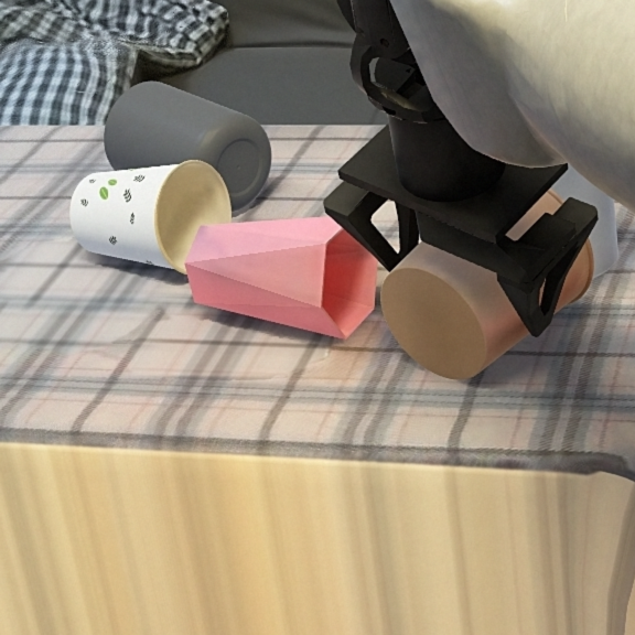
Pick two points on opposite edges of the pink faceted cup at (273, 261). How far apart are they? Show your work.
Real size ≈ 11.2 cm
Edges: (193, 242), (375, 287)
Apparent size = sqrt((375 - 193)^2 + (287 - 242)^2) = 187 px
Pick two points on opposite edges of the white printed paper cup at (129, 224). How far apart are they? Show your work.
Real size ≈ 10.3 cm
Edges: (72, 232), (231, 211)
Apparent size = sqrt((231 - 72)^2 + (232 - 211)^2) = 160 px
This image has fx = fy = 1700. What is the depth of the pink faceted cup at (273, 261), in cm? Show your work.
Depth = focal length * real size / apparent size = 1700 * 11.2 / 187 = 101.8 cm
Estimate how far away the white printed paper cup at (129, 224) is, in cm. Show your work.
Depth = focal length * real size / apparent size = 1700 * 10.3 / 160 = 109.4 cm
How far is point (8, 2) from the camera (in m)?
1.941
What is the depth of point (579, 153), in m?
0.606
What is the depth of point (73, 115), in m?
1.774
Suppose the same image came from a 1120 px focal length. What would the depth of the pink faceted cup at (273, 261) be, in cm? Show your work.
Depth = focal length * real size / apparent size = 1120 * 11.2 / 187 = 67.1 cm
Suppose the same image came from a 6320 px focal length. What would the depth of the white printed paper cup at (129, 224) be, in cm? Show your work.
Depth = focal length * real size / apparent size = 6320 * 10.3 / 160 = 406.9 cm
